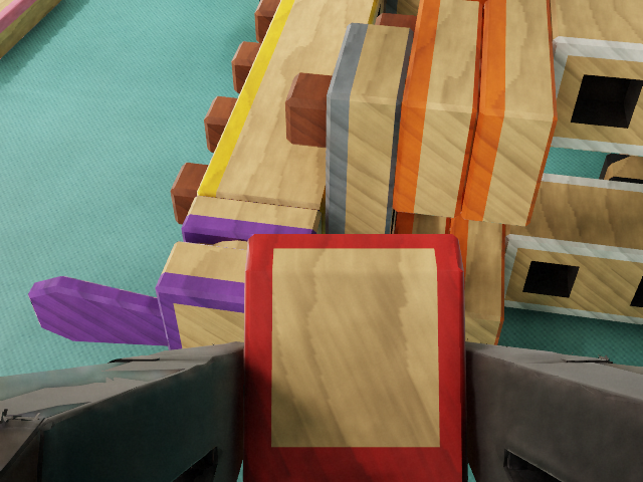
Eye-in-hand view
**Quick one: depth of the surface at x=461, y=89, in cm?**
16.4cm

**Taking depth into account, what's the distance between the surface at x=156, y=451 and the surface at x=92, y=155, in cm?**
24.5cm

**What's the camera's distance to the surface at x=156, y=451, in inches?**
2.9in

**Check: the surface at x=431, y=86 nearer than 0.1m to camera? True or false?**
false

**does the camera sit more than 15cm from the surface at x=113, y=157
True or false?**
true

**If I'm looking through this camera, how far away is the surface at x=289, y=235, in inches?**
4.5in

